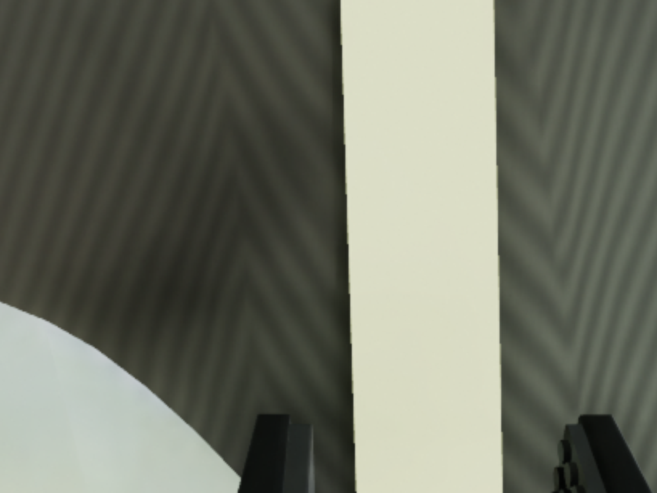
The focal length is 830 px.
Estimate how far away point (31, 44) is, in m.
0.138
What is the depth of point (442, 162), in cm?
13.6
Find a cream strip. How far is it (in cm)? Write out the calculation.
Location: (410, 336)
Edges: (353, 412), (501, 408)
Size in pixels = √((501 − 353)² + (412 − 408)²) = 148 px
Physical size ≈ 2.5 cm
Depth = focal length × physical size ÷ size in pixels = 830 × 2.5 ÷ 148 = 14.0 cm
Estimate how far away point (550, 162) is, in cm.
13.8
